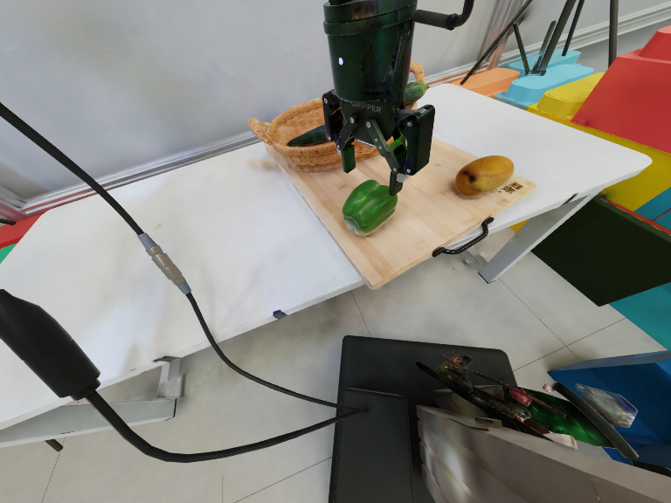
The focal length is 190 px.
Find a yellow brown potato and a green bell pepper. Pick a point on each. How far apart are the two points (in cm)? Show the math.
Yellow brown potato: pixel (479, 175), depth ≈ 31.6 cm
Green bell pepper: pixel (362, 203), depth ≈ 29.6 cm
Difference across the image ≈ 20.0 cm
Depth difference = 31.6 - 29.6 = 2.0 cm
Total distance = √(difference across the image² + depth difference²) = √(20.0² + 2.0²) = 20.1 cm
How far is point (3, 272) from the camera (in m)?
0.456
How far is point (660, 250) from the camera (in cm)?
54.0
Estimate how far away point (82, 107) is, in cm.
58.9
